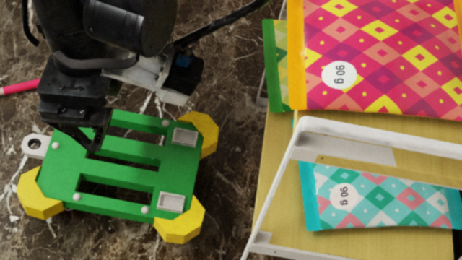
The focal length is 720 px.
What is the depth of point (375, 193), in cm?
68.6
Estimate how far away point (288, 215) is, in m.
0.684
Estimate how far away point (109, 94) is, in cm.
79.4
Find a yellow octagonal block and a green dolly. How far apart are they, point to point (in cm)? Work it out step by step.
Yellow octagonal block: at (35, 203), depth ≈ 77.2 cm
Green dolly: at (183, 217), depth ≈ 78.6 cm
Difference in the image plane ≈ 16.0 cm
Depth difference = 78.6 - 77.2 = 1.4 cm
Total distance = sqrt(difference in the image plane^2 + depth difference^2) = sqrt(16.0^2 + 1.4^2) = 16.1 cm
